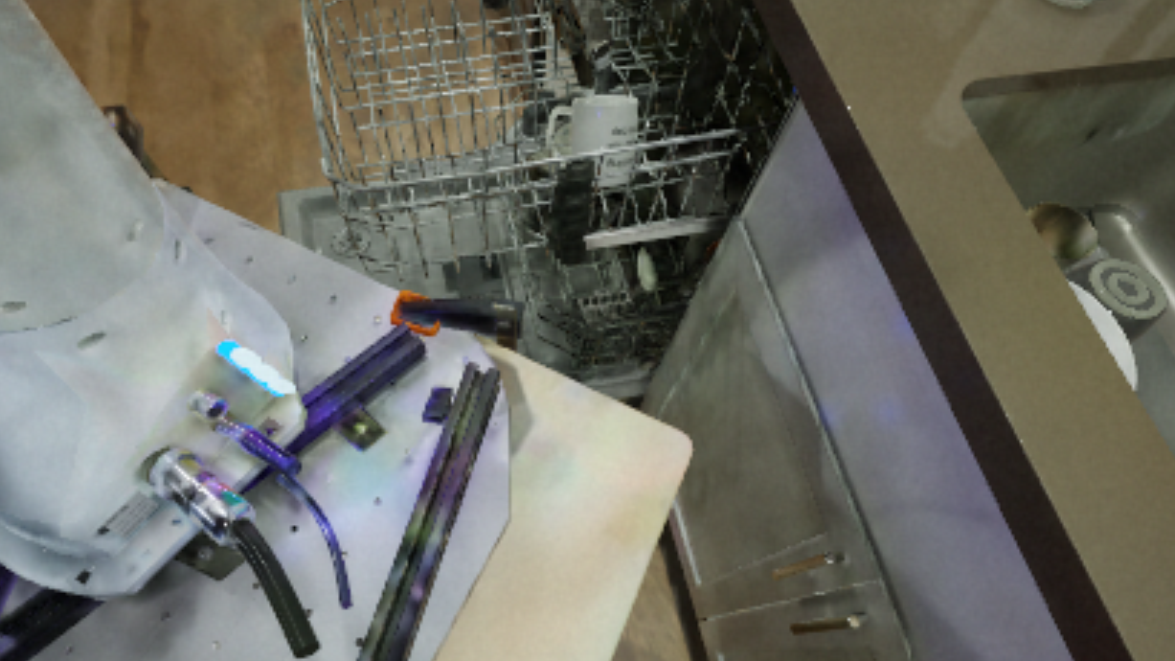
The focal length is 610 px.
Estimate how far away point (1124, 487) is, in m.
0.371
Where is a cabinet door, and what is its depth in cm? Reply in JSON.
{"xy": [754, 426], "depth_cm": 76.2}
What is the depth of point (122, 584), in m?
0.356
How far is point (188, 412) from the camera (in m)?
0.342
